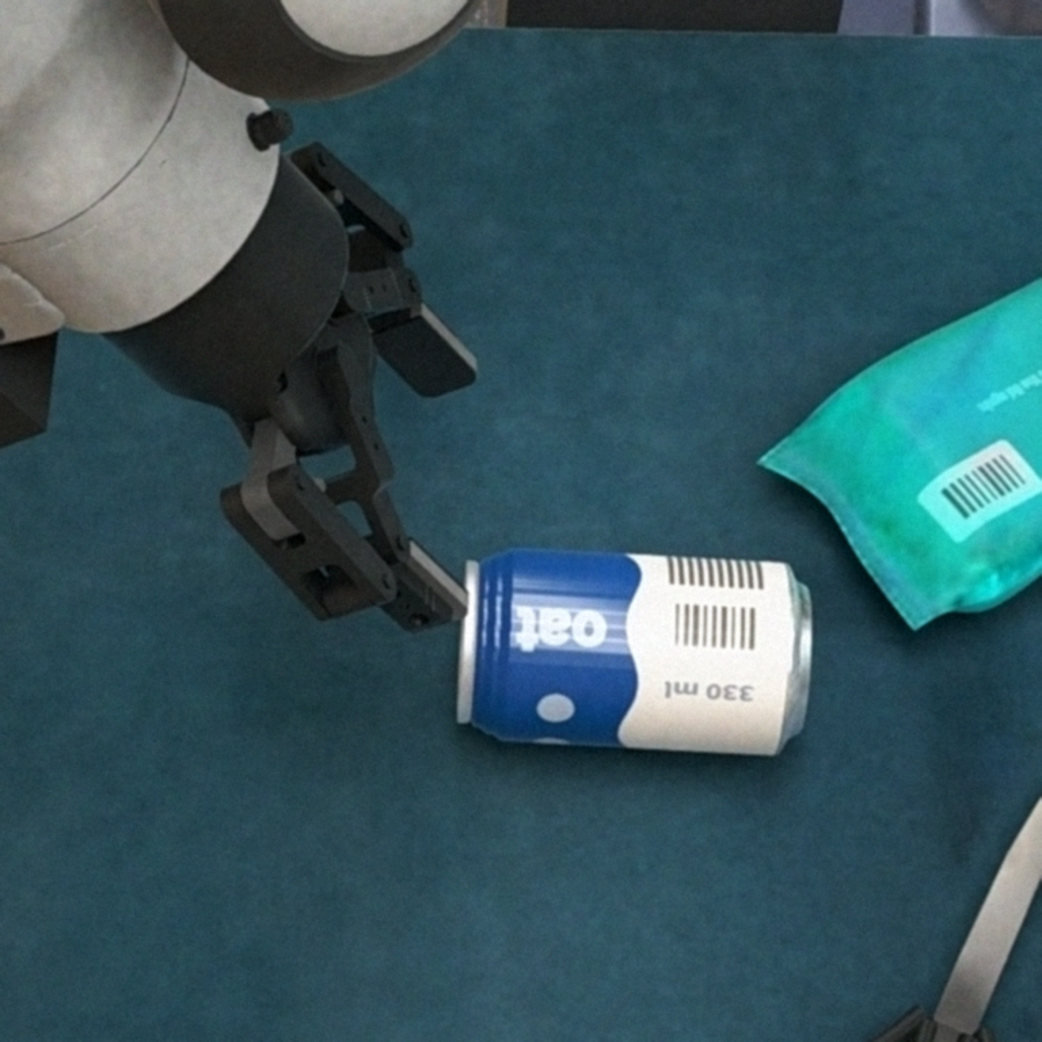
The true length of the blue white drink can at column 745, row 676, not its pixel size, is 12 centimeters.
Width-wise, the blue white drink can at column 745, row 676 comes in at 6 centimeters.
